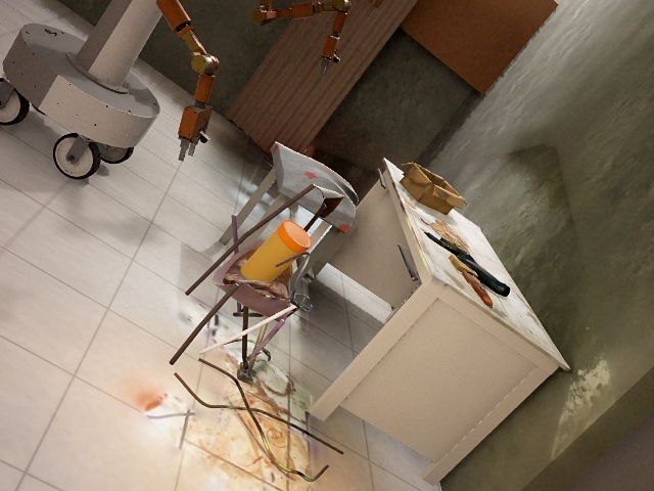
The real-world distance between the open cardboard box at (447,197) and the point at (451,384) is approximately 0.87 m.
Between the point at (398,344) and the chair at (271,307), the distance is 0.43 m.
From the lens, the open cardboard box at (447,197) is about 2.80 m away.
